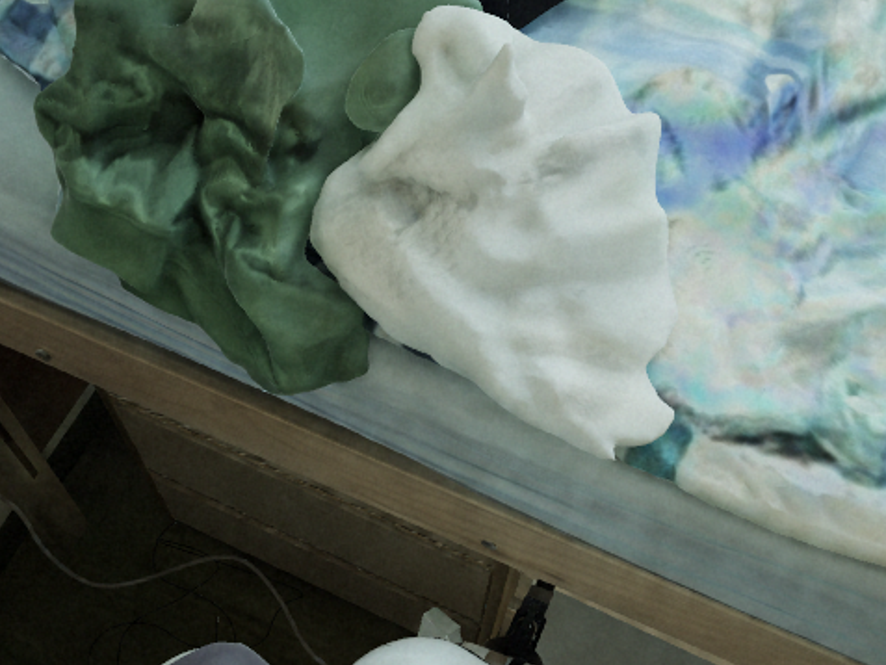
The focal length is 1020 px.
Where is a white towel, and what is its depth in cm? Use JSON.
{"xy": [515, 233], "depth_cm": 76.0}
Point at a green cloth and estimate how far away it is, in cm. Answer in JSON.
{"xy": [244, 78], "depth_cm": 79.0}
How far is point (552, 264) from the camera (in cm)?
75.5
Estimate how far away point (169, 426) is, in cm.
146.9
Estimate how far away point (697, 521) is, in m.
0.79
